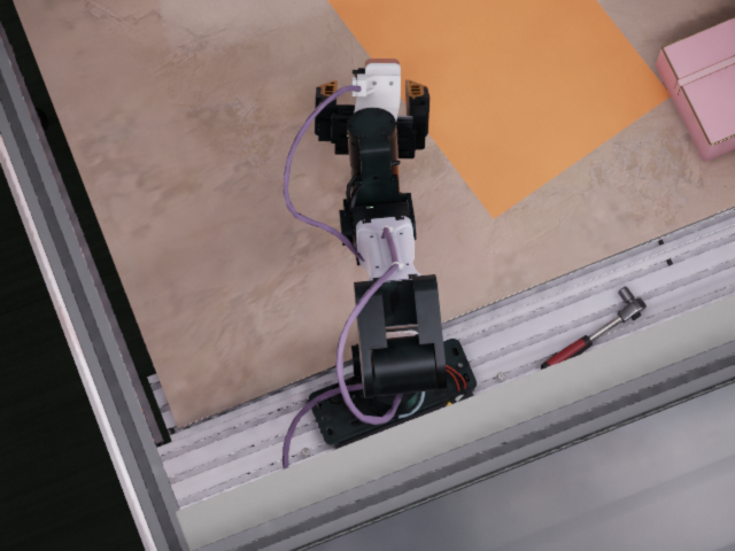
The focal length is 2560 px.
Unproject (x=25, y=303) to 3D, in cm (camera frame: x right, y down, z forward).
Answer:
(-53.3, 4.4, 399.3)

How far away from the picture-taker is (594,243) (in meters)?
3.197

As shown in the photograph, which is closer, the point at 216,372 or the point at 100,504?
the point at 216,372

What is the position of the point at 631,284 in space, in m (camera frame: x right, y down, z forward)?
(0.327, 0.011, 3.183)

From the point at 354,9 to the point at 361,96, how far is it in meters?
0.278

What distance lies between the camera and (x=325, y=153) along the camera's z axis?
3228mm

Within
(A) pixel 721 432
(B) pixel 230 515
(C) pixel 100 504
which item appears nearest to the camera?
(B) pixel 230 515

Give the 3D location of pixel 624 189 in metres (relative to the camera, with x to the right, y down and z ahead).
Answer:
(0.322, -0.107, 3.215)

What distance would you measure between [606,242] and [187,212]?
0.525 m

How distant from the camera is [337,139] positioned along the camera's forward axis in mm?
3082

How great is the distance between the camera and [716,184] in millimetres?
3217

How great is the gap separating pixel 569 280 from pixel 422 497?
1.106 metres

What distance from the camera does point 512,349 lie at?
3.171m

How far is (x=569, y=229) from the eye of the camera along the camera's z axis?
320.2 cm

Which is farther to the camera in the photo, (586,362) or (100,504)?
(100,504)

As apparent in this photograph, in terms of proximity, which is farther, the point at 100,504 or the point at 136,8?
the point at 100,504

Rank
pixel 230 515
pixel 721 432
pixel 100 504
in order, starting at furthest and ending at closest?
pixel 100 504 > pixel 721 432 > pixel 230 515

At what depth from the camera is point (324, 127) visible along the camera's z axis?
3.090 metres

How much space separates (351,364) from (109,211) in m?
0.360

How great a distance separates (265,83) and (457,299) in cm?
37.2

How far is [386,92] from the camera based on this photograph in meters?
3.029

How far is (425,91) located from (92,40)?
1.499 ft

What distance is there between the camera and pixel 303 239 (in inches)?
125.93
